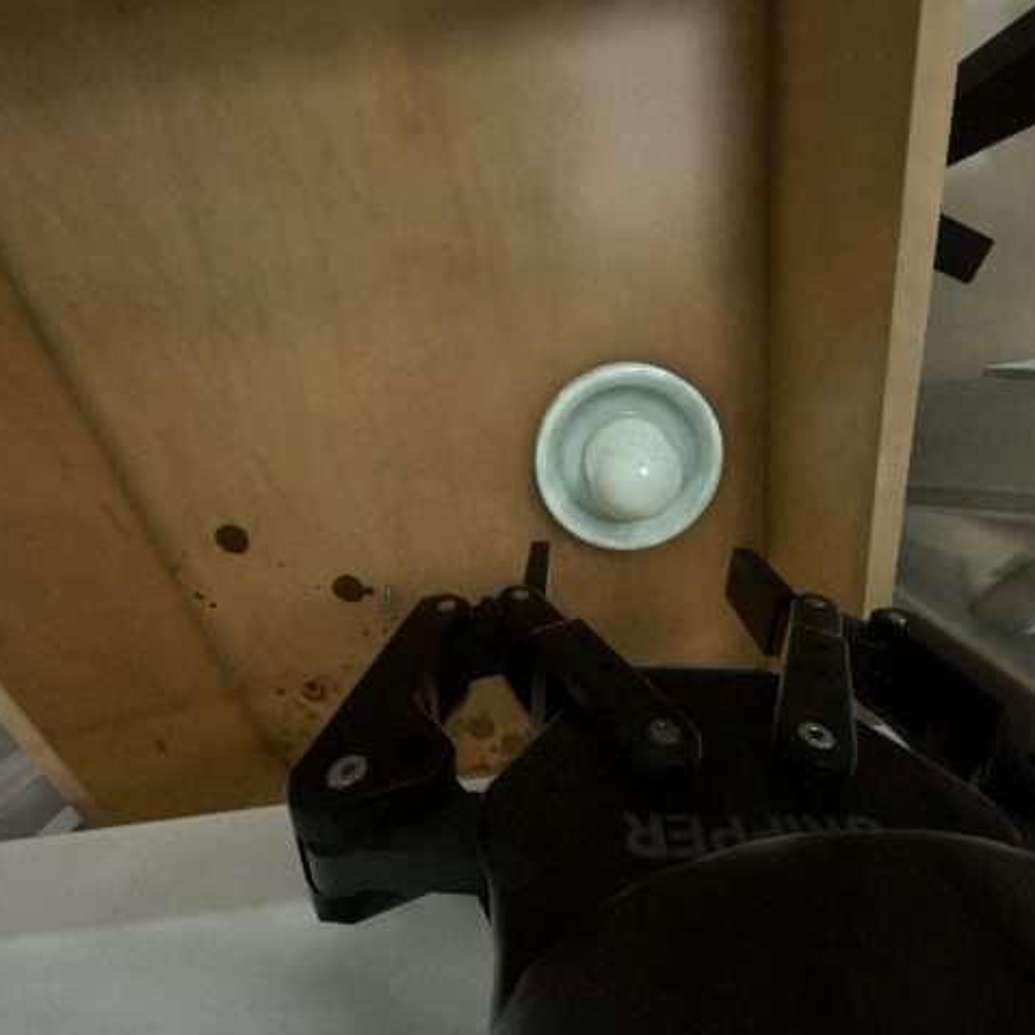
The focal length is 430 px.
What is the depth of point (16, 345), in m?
0.206
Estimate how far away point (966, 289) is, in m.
0.857
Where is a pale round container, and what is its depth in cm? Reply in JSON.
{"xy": [654, 475], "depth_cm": 18.6}
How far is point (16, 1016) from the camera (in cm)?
14.0
